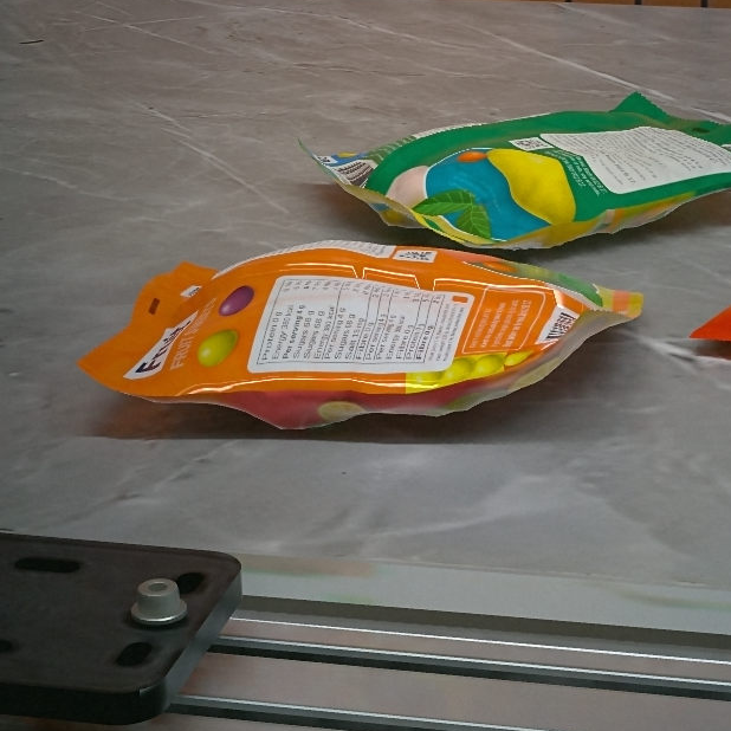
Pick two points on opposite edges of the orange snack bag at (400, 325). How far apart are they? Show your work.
Actual span ~ 17.2 cm
Edges: (84, 356), (642, 303)
Span in pixels = sqrt((642 - 84)**2 + (356 - 303)**2) = 561 px
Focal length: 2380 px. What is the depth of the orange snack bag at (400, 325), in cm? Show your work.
Depth = focal length * actual span / span in pixels = 2380 * 17.2 / 561 = 73.0 cm
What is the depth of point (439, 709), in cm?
53.4
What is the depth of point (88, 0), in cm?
125.8
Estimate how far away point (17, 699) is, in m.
0.502
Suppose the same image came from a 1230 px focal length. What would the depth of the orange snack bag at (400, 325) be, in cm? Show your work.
Depth = focal length * actual span / span in pixels = 1230 * 17.2 / 561 = 37.7 cm
